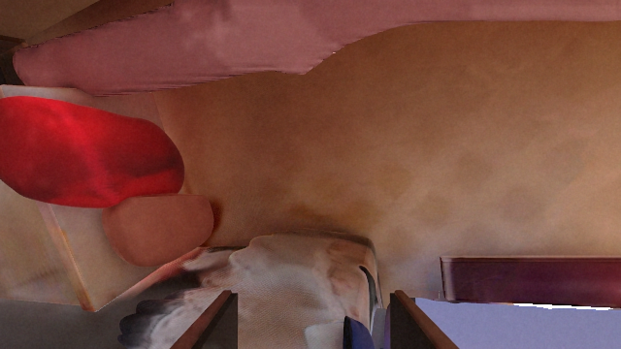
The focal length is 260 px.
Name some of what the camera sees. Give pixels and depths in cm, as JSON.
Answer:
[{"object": "reddish-brown rounded block", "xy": [151, 226], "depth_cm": 36.1}, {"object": "red pouch", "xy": [81, 159], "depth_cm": 29.4}]

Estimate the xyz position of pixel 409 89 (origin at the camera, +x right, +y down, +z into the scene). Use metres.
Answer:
(0.140, -0.119, 0.360)

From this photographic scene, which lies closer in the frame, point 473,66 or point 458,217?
point 473,66

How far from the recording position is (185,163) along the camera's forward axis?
518 millimetres

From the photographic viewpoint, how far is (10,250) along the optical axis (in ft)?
1.241

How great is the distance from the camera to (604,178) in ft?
1.043

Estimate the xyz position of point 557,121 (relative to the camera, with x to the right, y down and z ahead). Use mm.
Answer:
(307, -66, 318)

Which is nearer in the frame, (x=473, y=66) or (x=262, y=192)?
(x=473, y=66)

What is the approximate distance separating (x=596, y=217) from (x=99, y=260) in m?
0.663

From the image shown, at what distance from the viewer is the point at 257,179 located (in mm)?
475

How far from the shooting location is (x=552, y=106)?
1.037ft

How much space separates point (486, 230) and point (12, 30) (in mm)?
962

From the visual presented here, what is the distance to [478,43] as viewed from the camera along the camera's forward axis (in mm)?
323

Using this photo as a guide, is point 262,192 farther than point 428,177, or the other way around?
point 262,192

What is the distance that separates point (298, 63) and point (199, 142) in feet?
0.988

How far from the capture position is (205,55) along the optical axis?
28.0cm

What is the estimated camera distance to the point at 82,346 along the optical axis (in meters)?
0.302

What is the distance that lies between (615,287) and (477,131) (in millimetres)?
264
